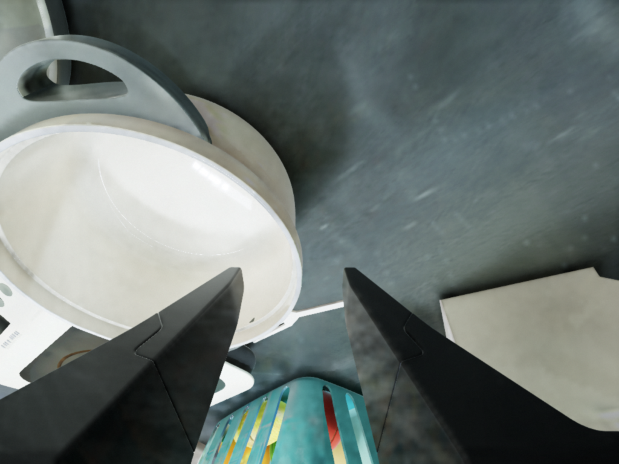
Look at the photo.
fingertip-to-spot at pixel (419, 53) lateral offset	Right 4.9 cm
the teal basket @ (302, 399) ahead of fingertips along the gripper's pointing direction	6.1 cm
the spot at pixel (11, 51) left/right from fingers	Left 7.0 cm
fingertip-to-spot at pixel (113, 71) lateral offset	Left 4.6 cm
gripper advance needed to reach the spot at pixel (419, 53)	5.5 cm
